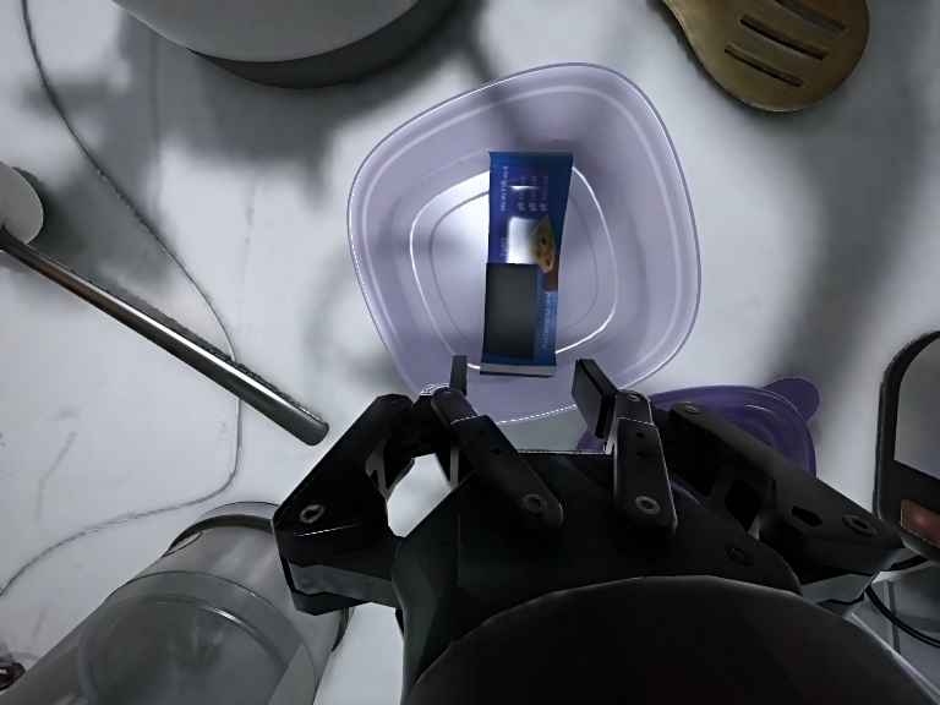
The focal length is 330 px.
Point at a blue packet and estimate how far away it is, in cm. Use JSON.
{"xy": [535, 212], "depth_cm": 19.8}
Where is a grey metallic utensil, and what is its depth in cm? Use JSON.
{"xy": [14, 233], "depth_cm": 20.7}
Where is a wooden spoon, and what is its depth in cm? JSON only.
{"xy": [709, 38], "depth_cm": 18.7}
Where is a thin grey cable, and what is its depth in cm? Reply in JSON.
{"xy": [69, 130], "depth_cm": 21.6}
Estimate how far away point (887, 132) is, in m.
0.198
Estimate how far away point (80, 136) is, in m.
0.219
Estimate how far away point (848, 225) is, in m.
0.209
